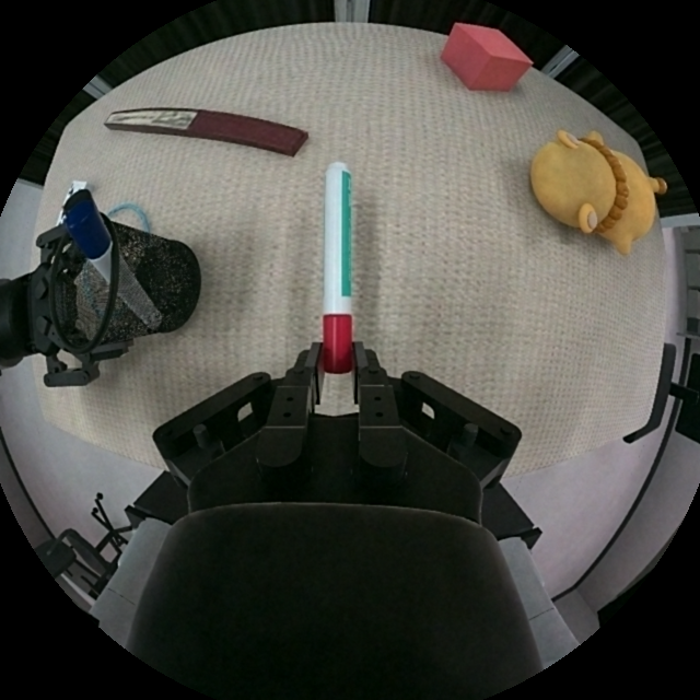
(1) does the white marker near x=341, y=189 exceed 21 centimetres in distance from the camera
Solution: No
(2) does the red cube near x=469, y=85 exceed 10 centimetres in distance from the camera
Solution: Yes
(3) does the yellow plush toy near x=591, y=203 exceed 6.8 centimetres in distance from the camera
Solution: Yes
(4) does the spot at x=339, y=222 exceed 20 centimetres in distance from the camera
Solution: No
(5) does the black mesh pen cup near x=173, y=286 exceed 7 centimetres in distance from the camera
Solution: Yes
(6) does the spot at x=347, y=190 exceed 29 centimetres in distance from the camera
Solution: No
